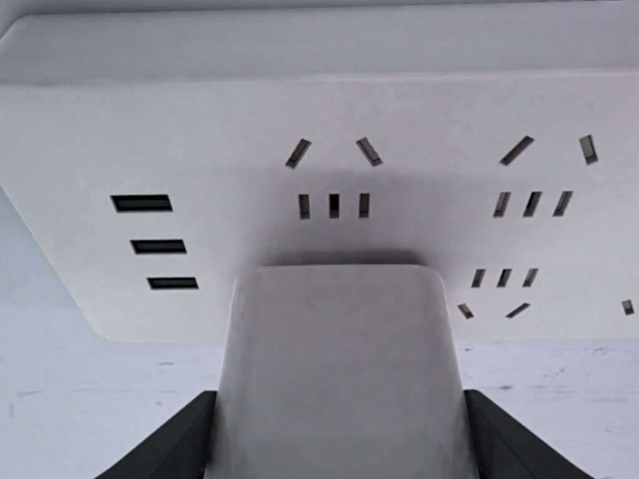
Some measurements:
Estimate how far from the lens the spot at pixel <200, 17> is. 4.1 inches.
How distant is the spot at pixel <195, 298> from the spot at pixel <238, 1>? 2.9 inches.
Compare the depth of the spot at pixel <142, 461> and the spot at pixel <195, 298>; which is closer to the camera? The spot at pixel <142, 461>.
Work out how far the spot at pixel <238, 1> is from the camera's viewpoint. 4.2 inches.
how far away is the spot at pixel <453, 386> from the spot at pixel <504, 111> 2.0 inches.
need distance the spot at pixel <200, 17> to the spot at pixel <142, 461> 3.2 inches.
